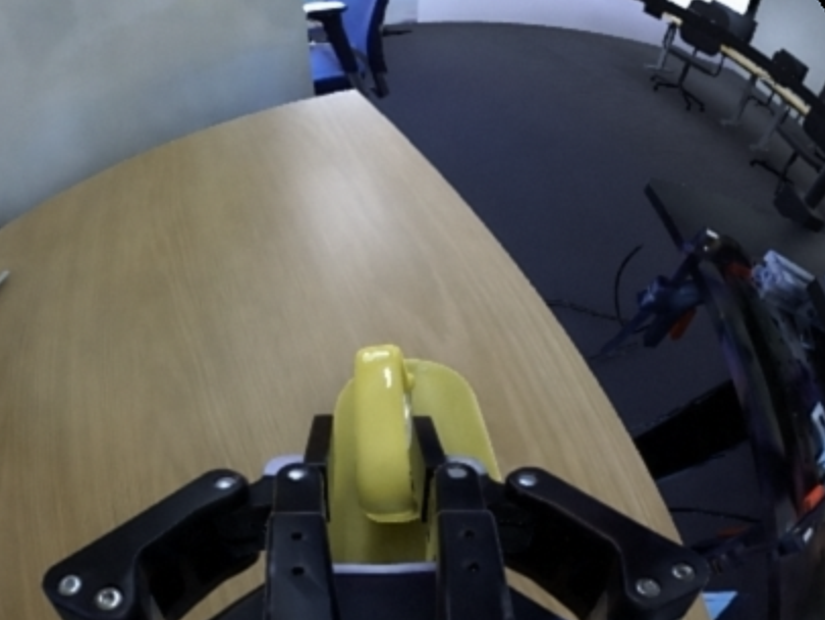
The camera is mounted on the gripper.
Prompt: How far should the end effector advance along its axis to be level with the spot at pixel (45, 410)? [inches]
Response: ~3.9 in

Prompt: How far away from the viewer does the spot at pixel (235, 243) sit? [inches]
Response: ~13.0 in

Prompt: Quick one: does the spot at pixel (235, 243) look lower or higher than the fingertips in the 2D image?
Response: higher

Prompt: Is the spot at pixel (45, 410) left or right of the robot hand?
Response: left

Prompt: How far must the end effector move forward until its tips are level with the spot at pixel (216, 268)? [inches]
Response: ~7.5 in

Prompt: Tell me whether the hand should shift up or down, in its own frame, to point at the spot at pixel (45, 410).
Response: down

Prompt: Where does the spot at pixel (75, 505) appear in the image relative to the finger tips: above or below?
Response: below

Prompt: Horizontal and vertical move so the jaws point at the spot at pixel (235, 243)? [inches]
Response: 4.6 in left and 3.0 in up

